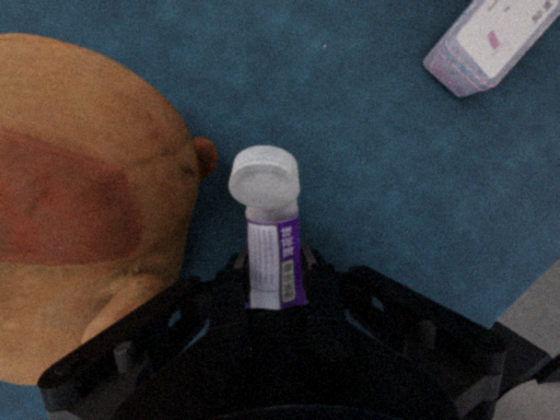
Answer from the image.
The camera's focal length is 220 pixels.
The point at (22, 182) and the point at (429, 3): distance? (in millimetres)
305 millimetres
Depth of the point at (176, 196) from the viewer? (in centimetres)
9.7 centimetres
